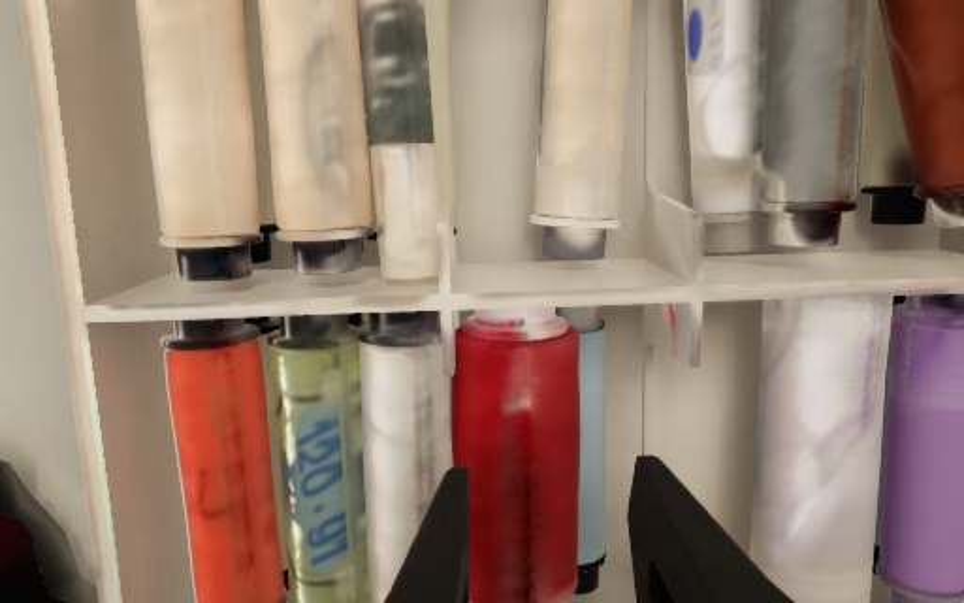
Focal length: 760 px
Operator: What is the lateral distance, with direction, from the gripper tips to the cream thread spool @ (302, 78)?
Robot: I'd say 3.6 centimeters left.
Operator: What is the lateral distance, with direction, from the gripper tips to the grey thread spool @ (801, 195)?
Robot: I'd say 3.8 centimeters right.
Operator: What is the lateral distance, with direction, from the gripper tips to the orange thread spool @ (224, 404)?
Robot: I'd say 5.0 centimeters left.
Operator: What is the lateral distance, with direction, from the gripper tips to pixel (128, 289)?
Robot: I'd say 6.9 centimeters left.
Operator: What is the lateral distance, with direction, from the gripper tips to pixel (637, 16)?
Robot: I'd say 1.7 centimeters right.
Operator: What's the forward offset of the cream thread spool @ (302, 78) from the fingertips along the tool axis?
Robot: Around 2.6 centimeters to go.
